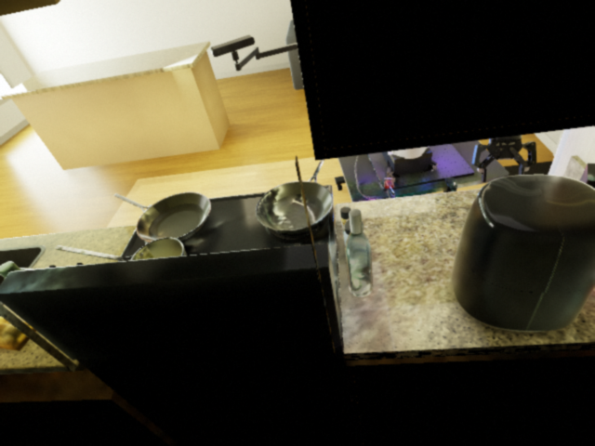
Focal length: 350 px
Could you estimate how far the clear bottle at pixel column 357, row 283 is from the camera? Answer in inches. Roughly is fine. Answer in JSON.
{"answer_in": 38}

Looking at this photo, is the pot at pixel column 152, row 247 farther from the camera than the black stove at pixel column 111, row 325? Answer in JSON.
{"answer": true}

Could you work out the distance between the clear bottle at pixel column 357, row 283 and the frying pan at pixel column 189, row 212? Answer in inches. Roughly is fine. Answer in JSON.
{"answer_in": 29}

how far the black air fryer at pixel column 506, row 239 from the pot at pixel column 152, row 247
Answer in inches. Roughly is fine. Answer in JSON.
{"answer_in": 38}

